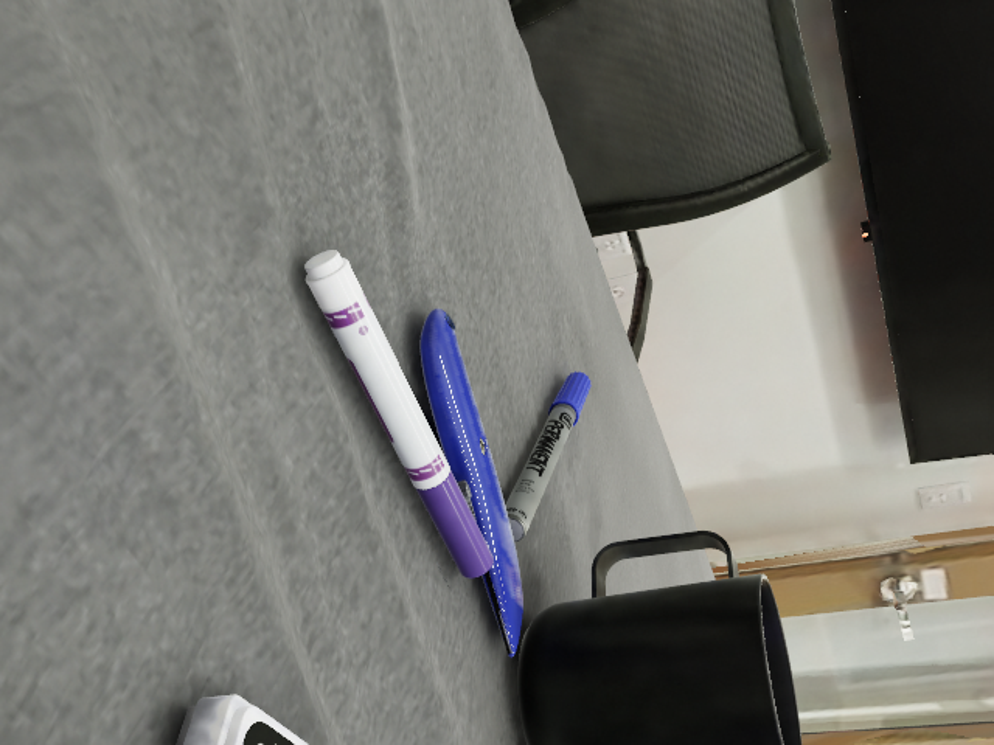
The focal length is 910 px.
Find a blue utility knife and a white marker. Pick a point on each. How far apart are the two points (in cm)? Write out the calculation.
Blue utility knife: pixel (503, 579), depth ≈ 36.6 cm
White marker: pixel (393, 407), depth ≈ 30.9 cm
Difference in the image plane ≈ 8.1 cm
Depth difference = 36.6 - 30.9 = 5.7 cm
Total distance = √(difference in the image plane² + depth difference²) = √(8.1² + 5.7²) = 9.9 cm
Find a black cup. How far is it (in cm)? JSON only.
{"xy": [569, 665], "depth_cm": 36.9}
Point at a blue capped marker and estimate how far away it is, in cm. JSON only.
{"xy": [533, 472], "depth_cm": 42.9}
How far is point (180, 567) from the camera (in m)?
0.216
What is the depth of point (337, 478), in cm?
28.4
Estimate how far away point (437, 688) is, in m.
0.312
